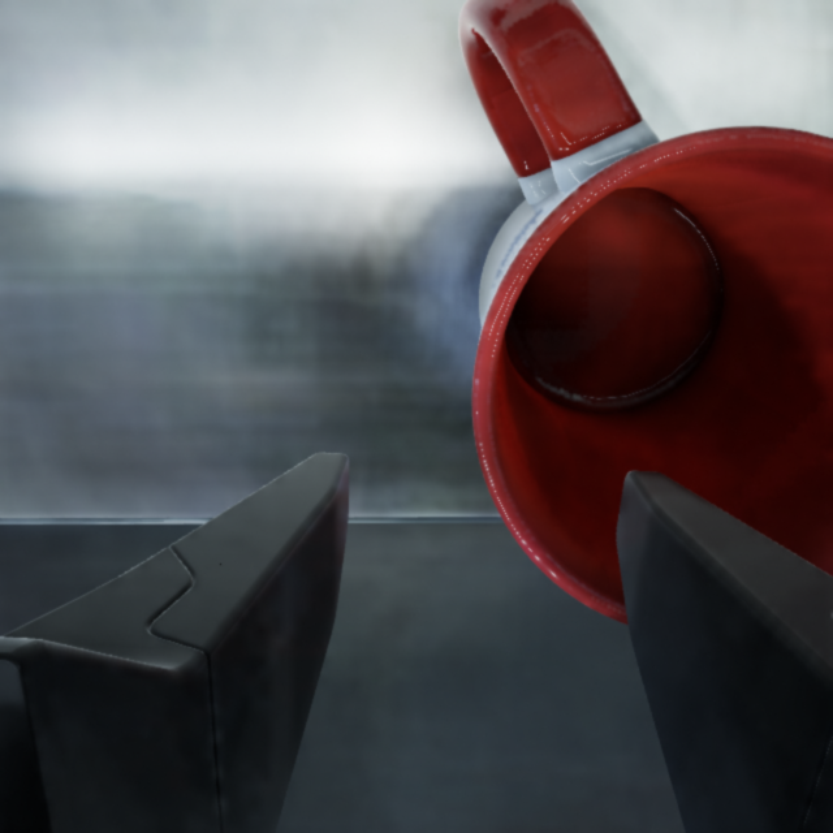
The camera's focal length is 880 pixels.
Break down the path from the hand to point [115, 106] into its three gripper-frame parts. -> Left 9 cm / up 3 cm / forward 15 cm.
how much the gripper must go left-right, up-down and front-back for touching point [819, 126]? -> Right 9 cm / up 3 cm / forward 15 cm.
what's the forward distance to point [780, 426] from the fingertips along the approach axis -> ~8 cm.
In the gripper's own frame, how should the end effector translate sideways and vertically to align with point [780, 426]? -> Right 7 cm / down 3 cm.
